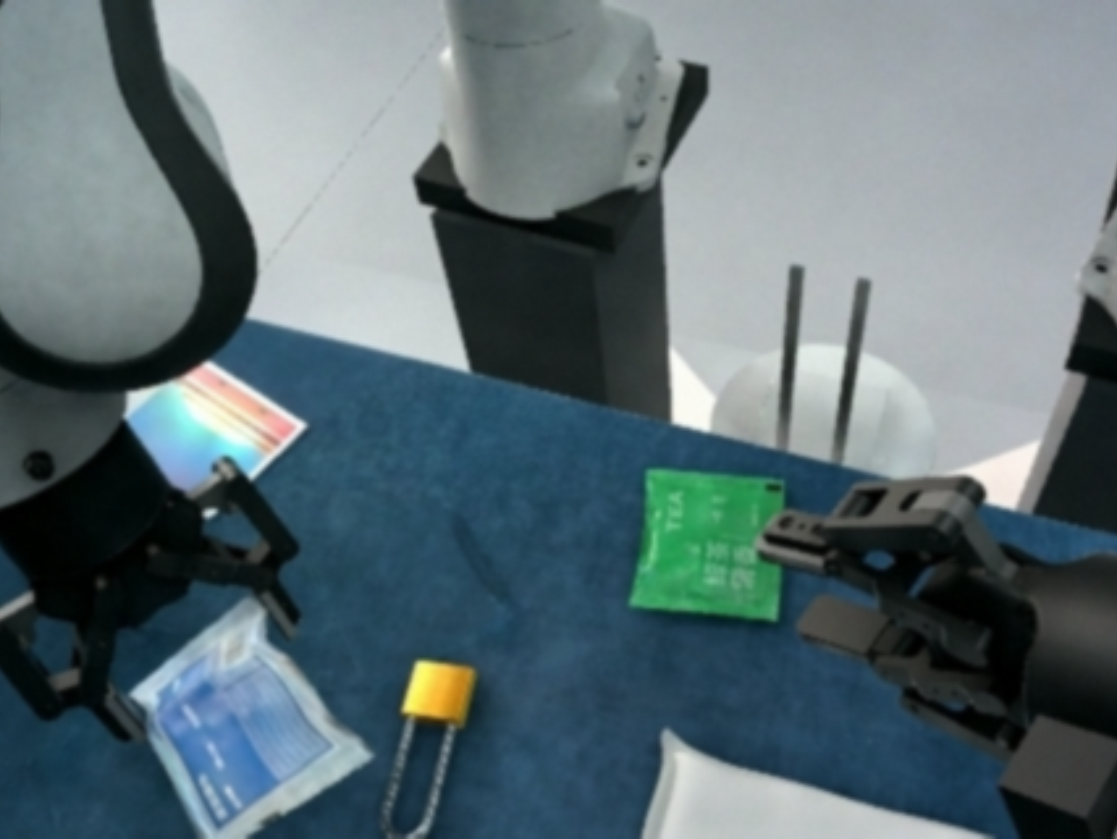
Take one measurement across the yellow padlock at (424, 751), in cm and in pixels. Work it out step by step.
Actual size ≈ 2.9 cm
Opposite edges: (398, 744), (448, 758)
Apparent size = √((448 − 398)² + (758 − 744)²) = 52 px
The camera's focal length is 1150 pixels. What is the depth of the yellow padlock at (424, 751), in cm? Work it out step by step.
Distance = focal length × actual size ÷ apparent size = 1150 × 2.9 ÷ 52 = 64.1 cm
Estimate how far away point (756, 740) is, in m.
0.634
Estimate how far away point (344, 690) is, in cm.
66.8
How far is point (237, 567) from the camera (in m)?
0.576
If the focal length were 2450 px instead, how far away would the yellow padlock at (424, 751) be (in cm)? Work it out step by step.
Distance = focal length × actual size ÷ apparent size = 2450 × 2.9 ÷ 52 = 136.6 cm
